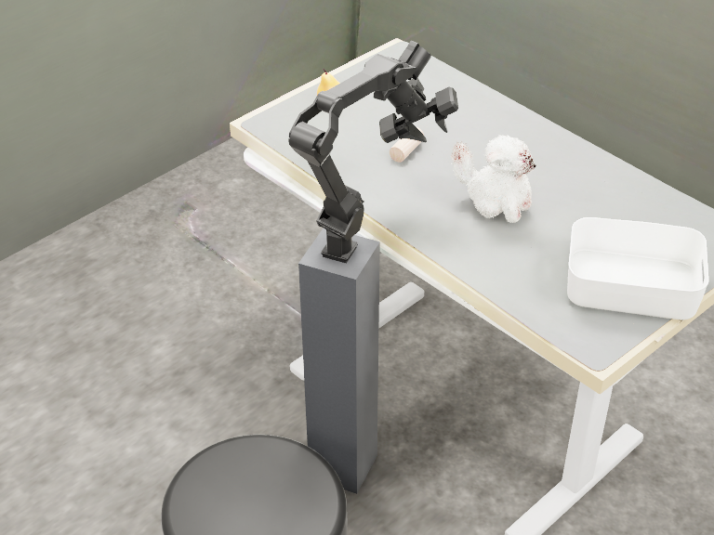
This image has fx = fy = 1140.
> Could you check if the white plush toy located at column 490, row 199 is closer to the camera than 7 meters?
yes
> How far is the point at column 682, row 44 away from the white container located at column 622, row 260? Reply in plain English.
It comes to 1.10 meters.
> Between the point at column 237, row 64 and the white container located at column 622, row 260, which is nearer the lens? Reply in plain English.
the white container located at column 622, row 260
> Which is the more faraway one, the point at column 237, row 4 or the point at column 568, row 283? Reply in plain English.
The point at column 237, row 4 is further away.
